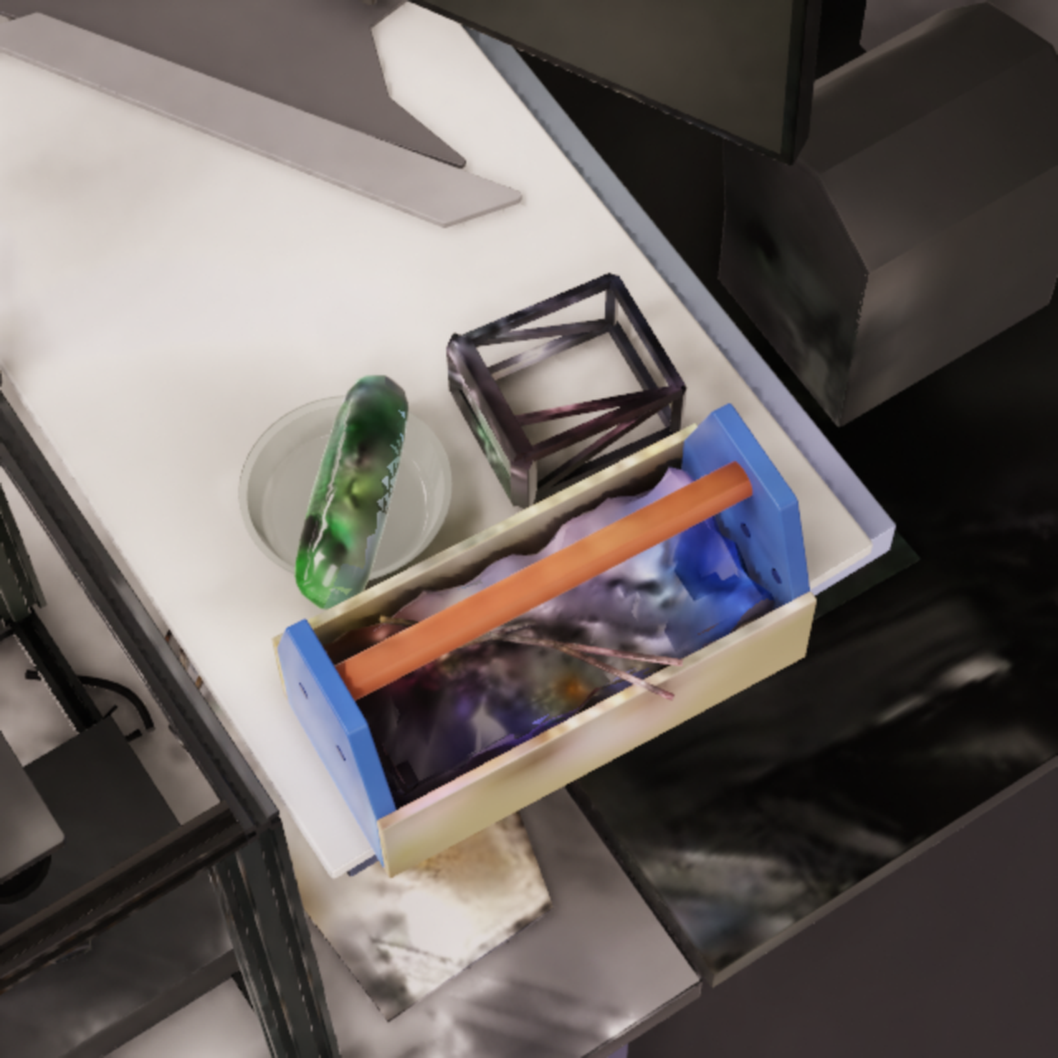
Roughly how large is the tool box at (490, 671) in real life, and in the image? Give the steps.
Real size ≈ 25.8 cm
Edges: (322, 761), (798, 507)
Apparent size = √((798 − 322)² + (761 − 507)²) = 540 px
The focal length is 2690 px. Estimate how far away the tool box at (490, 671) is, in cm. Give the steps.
Distance from the camera = focal length × real size / apparent size = 2690 × 25.8 / 540 = 128.5 cm
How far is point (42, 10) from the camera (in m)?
1.566
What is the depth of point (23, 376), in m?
1.460
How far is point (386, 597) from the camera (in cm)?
132.8
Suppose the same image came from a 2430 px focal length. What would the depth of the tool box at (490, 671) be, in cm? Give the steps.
Distance from the camera = focal length × real size / apparent size = 2430 × 25.8 / 540 = 116.1 cm
